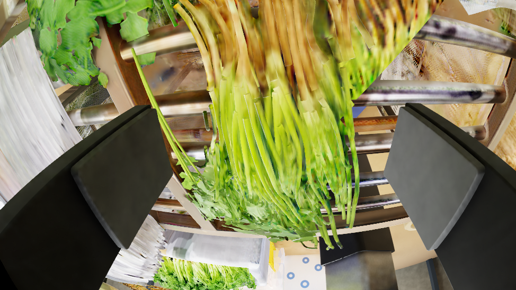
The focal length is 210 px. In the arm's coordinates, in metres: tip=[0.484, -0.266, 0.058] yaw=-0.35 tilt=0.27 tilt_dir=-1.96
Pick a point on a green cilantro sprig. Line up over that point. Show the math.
Green cilantro sprig: pixel (186, 161)
Where the gripper would land: (279, 67)
Offset right in the image ~ -0.093 m
Offset up in the image ~ -0.103 m
Image right, in the arm's axes = (cos(yaw), sin(yaw)) = (cos(-0.35), sin(-0.35)) = (0.939, -0.343)
Image up, in the arm's axes = (-sin(yaw), cos(yaw)) = (0.343, 0.939)
Move = offset right * image right + offset up * image up = -0.093 * (0.939, -0.343) + (-0.103) * (0.343, 0.939) = (-0.123, -0.065) m
Goal = tip + move = (0.484, -0.266) + (-0.123, -0.065) = (0.361, -0.331) m
Length of the move = sqrt((-0.123)**2 + (-0.065)**2) = 0.139 m
Lined up already (within 0.02 m)? 0.139 >= 0.02, so no
